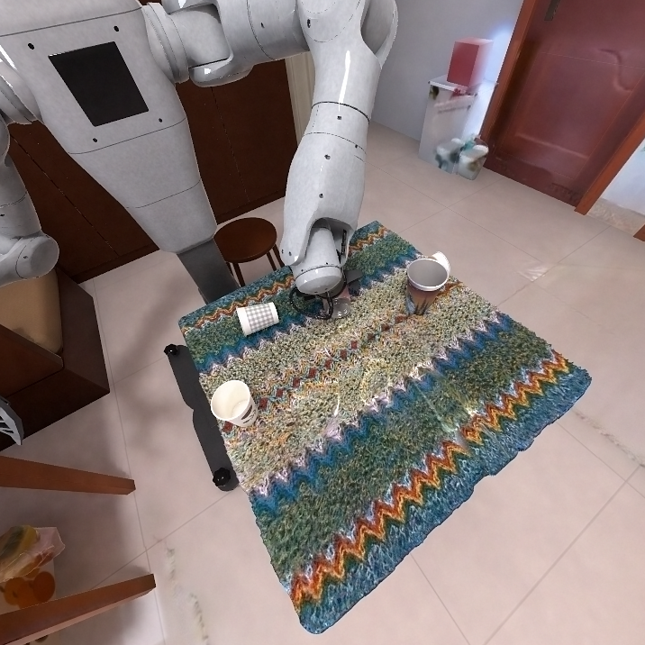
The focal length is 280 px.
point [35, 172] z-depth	145 cm.
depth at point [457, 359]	61 cm.
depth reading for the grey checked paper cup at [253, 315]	65 cm.
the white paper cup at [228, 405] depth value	56 cm.
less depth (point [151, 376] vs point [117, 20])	Point [117, 20].
